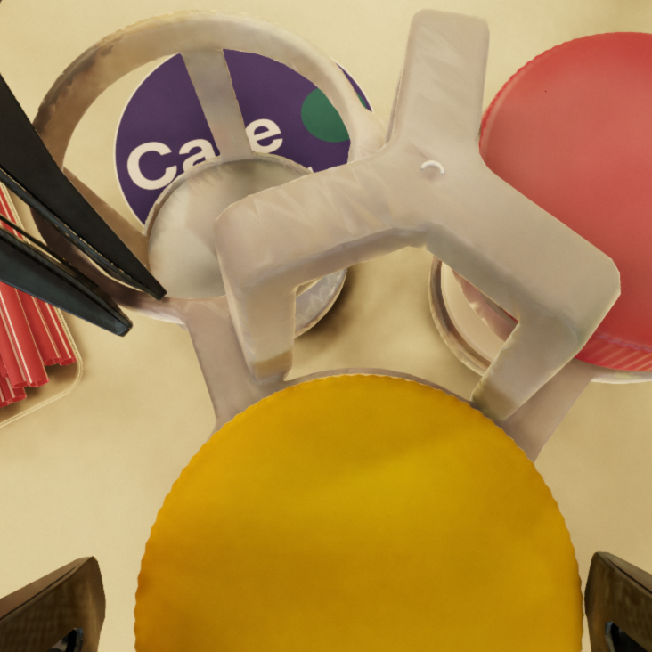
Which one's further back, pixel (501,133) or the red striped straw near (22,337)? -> the red striped straw near (22,337)
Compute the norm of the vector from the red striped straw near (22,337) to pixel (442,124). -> roughly 174 mm
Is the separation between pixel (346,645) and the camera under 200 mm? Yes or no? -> yes
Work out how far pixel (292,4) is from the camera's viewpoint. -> roughly 244 mm
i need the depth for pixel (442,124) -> roughly 75 mm
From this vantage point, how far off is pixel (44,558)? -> roughly 180 mm
